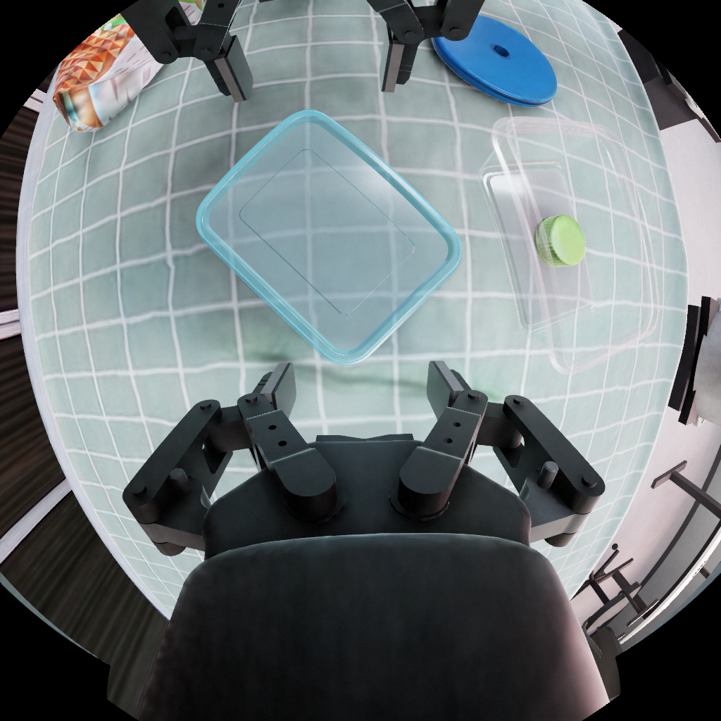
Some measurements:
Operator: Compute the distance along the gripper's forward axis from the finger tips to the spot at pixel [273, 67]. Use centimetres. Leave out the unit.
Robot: 5
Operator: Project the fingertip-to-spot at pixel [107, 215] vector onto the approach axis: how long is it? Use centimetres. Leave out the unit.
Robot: 3
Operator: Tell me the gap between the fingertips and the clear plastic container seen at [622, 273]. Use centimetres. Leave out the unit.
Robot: 20
